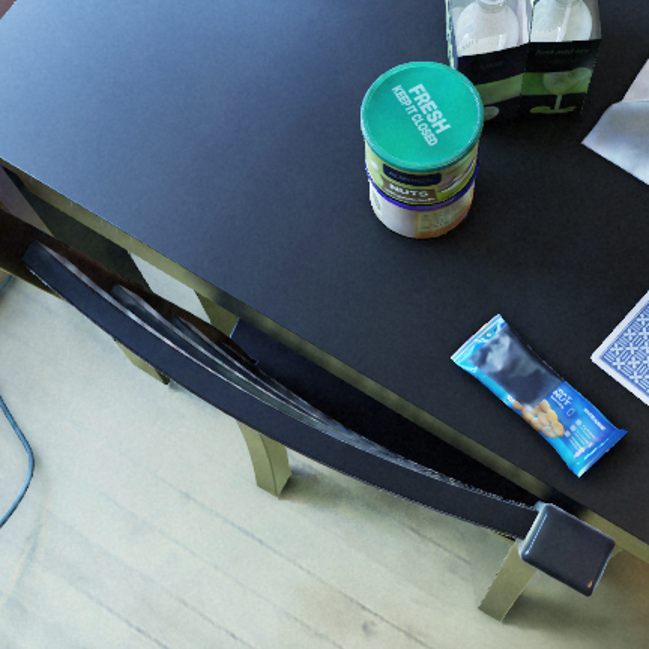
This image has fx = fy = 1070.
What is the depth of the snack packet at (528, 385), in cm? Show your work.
Real size ≈ 13.3 cm
Edges: (474, 335), (603, 455)
Apparent size = sqrt((603 - 474)^2 + (455 - 335)^2) = 176 px
Distance = focal length * real size / apparent size = 1070 * 13.3 / 176 = 80.9 cm
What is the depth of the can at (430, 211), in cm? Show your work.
Real size ≈ 7.7 cm
Edges: (374, 211), (469, 211)
Apparent size = 469 - 374 = 95 px
Distance = focal length * real size / apparent size = 1070 * 7.7 / 95 = 86.7 cm
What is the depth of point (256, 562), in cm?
152.7
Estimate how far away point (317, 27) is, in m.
0.944
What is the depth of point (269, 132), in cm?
91.2
